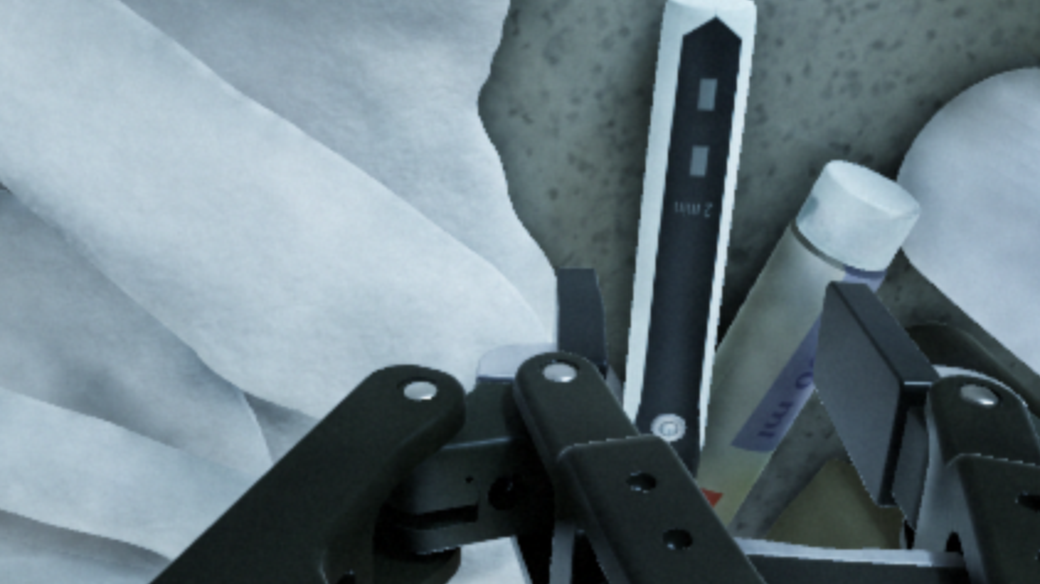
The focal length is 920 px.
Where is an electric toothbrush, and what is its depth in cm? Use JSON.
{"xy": [706, 141], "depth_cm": 23.9}
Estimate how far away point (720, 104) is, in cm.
23.6
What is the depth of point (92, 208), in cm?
18.0
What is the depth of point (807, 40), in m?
0.261
